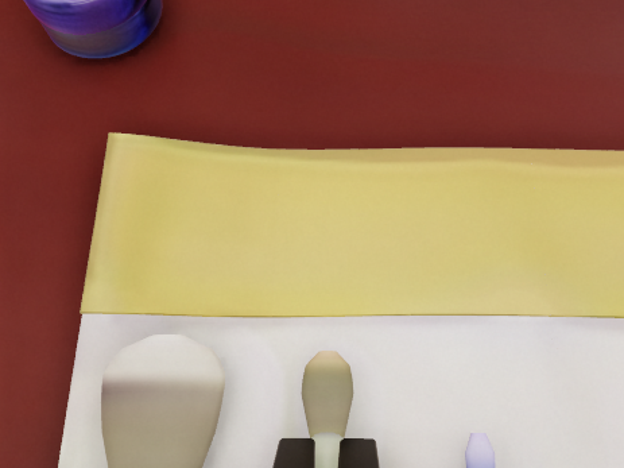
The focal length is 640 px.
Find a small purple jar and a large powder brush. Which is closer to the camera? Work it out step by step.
Small purple jar: at (89, 42), depth ~ 17.4 cm
Large powder brush: at (138, 405), depth ~ 13.0 cm
Comparison: 13.0 < 17.4
Closer to the camera: large powder brush
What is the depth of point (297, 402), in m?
0.141
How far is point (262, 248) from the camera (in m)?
0.155
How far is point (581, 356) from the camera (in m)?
0.144
